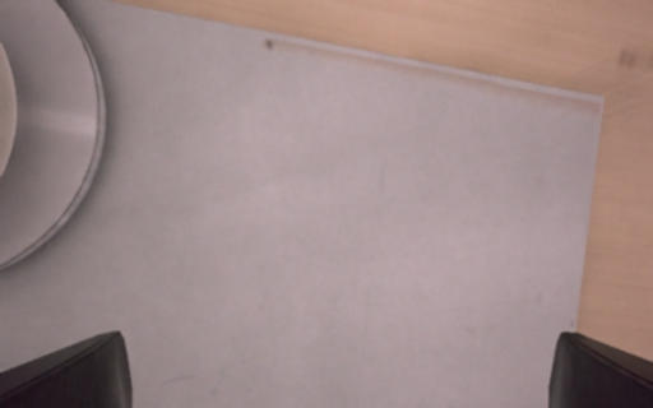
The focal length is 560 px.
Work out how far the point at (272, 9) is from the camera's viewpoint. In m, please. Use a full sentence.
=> Measured from the camera, the point at (272, 9) is 0.322 m away.
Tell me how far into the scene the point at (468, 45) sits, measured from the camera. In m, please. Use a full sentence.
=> Looking through the camera, the point at (468, 45) is about 0.342 m away.
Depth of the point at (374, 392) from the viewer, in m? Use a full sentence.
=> The photo places the point at (374, 392) at a depth of 0.305 m.
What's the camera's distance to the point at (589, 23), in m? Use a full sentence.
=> The point at (589, 23) is at a depth of 0.356 m.
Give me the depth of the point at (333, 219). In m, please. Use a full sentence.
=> The photo places the point at (333, 219) at a depth of 0.303 m.
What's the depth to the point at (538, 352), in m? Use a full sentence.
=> From the viewpoint of this photo, the point at (538, 352) is 0.322 m away.
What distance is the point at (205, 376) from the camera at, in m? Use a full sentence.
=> From the viewpoint of this photo, the point at (205, 376) is 0.290 m away.
